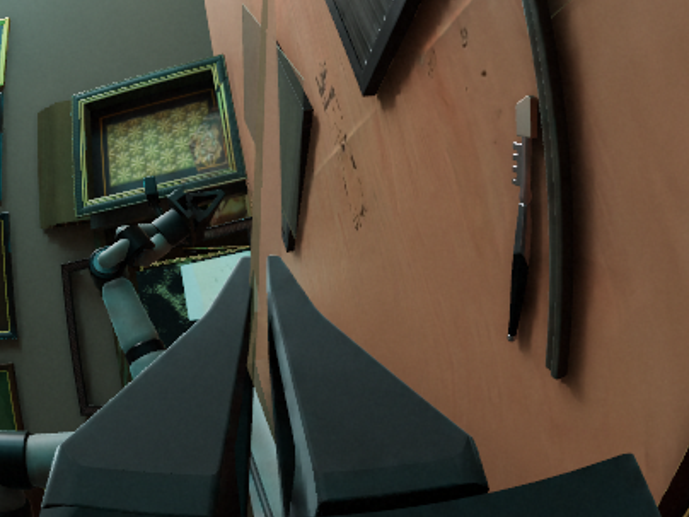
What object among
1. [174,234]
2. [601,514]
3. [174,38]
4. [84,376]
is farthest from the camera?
[174,38]

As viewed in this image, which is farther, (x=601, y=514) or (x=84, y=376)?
(x=84, y=376)

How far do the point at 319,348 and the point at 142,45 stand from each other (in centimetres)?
199.7

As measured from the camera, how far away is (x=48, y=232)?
1459 millimetres

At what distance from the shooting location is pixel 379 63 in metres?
0.444

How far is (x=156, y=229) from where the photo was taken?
77.0 cm

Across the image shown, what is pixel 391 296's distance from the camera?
564mm

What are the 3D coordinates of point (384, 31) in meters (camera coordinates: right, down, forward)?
(0.043, -0.210, 0.414)

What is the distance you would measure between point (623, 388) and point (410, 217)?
28.3 centimetres

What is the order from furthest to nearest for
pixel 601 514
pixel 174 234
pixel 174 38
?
1. pixel 174 38
2. pixel 174 234
3. pixel 601 514

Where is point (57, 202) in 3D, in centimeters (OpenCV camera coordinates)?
(-98.4, -17.4, 142.9)

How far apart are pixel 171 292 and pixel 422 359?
106.5 cm

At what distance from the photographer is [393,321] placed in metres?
0.571

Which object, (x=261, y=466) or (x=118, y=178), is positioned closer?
(x=261, y=466)

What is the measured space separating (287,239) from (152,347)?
37.9cm

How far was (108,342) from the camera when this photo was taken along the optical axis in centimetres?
147.0

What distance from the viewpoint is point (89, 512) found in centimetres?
3.9

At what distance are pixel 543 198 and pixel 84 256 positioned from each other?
157.2 centimetres

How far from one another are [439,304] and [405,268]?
7.2 centimetres

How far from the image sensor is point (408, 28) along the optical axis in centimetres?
40.1

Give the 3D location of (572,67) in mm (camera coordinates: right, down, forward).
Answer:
(139, -106, 247)

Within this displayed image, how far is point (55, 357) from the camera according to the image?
140.2 centimetres

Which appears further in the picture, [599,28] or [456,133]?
[456,133]
